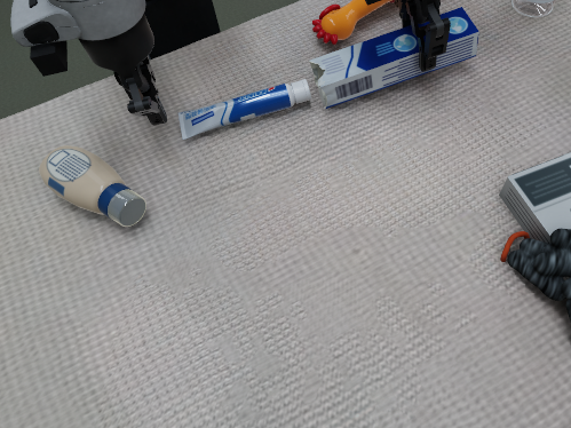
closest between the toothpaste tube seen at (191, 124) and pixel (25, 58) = The toothpaste tube seen at (191, 124).
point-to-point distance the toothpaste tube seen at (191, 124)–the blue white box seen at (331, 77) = 0.201 m.
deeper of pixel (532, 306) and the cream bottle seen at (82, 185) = The cream bottle seen at (82, 185).
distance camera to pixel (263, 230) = 0.610 m.
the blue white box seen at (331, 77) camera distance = 0.656 m.
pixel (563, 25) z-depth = 0.735 m.
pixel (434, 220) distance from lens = 0.592 m.
